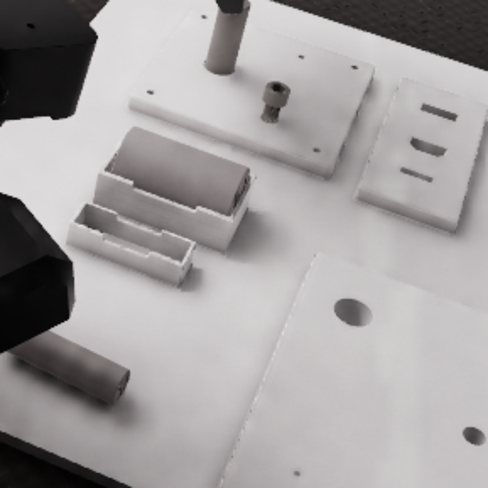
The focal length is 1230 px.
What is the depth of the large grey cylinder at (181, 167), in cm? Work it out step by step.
Actual size ≈ 2.8 cm
Edge pixels: (170, 200), (190, 145)
Apparent size = √((190 − 170)² + (200 − 145)²) = 59 px
Depth = focal length × actual size / apparent size = 1230 × 2.8 / 59 = 58.4 cm
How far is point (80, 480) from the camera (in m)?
0.459
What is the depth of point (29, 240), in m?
0.374
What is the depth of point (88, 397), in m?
0.482
